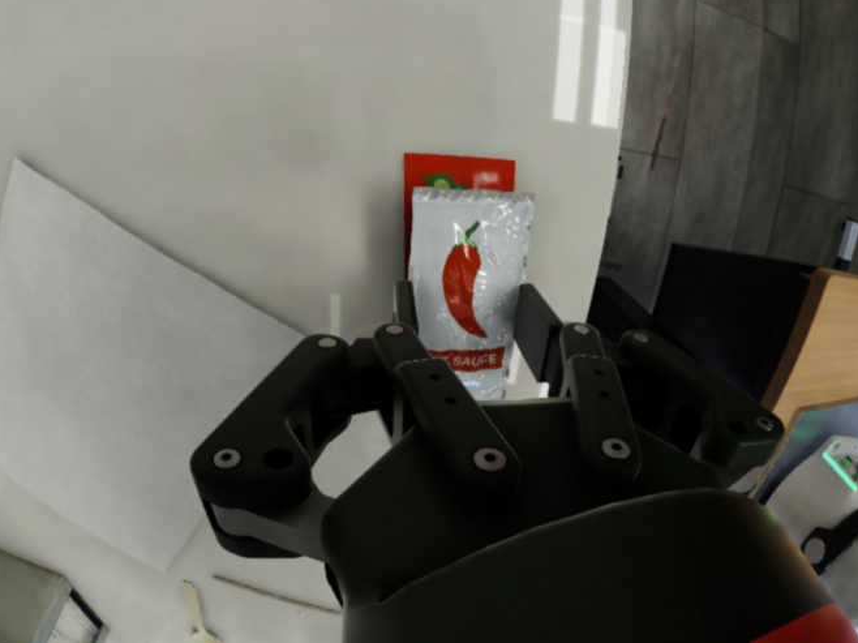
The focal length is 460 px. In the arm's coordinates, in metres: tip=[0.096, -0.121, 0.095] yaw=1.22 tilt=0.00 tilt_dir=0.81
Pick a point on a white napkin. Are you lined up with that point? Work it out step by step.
White napkin: at (65, 399)
Going straight down, the gripper lands at: (454, 280)
Gap right in the image: about -0.227 m
Gap up in the image: about -0.082 m
Image right, in the arm's axes = (cos(yaw), sin(yaw)) = (cos(1.22), sin(1.22)) = (0.344, 0.939)
Image up, in the arm's axes = (-sin(yaw), cos(yaw)) = (-0.939, 0.344)
Move = gap right * image right + gap up * image up = -0.227 * (0.344, 0.939) + (-0.082) * (-0.939, 0.344) = (-0.001, -0.241) m
Goal = tip + move = (0.096, -0.121) + (-0.001, -0.241) = (0.095, -0.362) m
Distance to move = sqrt((-0.001)^2 + (-0.241)^2) = 0.241 m
Lined up (within 0.02 m)? 0.241 >= 0.02, so no
